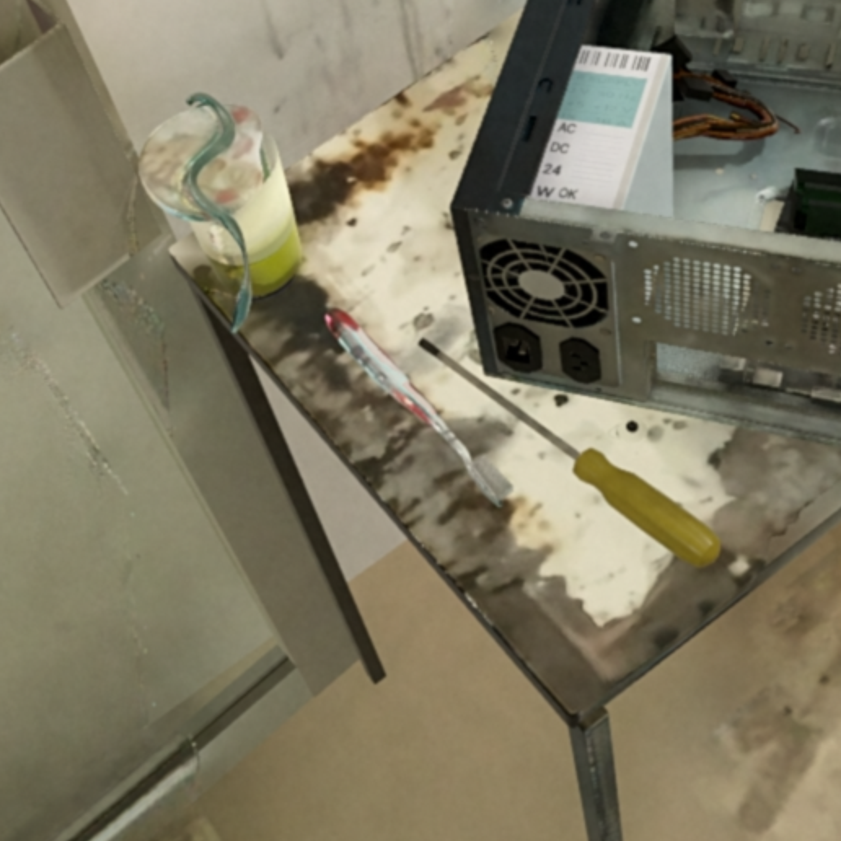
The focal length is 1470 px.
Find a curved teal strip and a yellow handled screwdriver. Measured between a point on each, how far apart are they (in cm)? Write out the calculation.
Curved teal strip: pixel (227, 123), depth ≈ 93.2 cm
Yellow handled screwdriver: pixel (685, 532), depth ≈ 81.0 cm
Offset across the image ≈ 34.7 cm
Depth offset = 93.2 − 81.0 = 12.2 cm
Distance = √(offset across the image² + depth offset²) = √(34.7² + 12.2²) = 36.8 cm
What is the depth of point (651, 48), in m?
1.04
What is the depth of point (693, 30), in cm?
102.0
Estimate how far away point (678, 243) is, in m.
0.75
